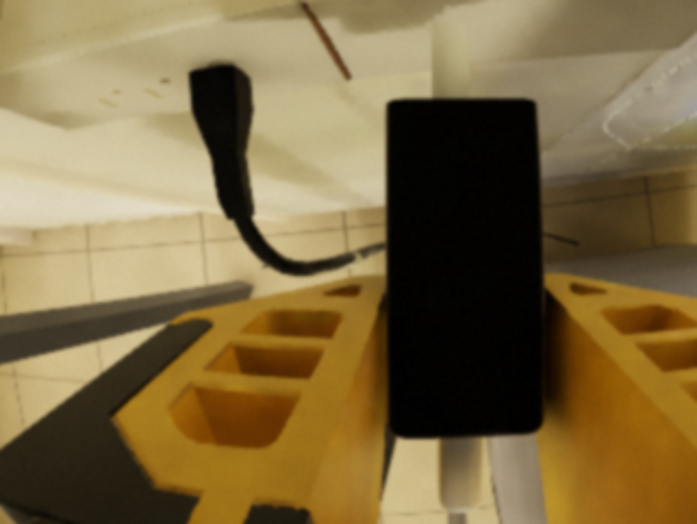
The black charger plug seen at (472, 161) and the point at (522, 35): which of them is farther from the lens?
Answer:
That's the point at (522, 35).
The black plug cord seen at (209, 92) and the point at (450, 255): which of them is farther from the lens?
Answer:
That's the black plug cord seen at (209, 92).
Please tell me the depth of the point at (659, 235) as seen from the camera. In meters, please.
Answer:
Approximately 1.248 m.
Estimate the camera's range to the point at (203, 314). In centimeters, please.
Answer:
Roughly 7.0 cm from the viewpoint.
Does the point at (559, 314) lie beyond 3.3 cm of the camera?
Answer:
Yes
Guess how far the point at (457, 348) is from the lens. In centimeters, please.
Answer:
Looks like 7.2 cm.
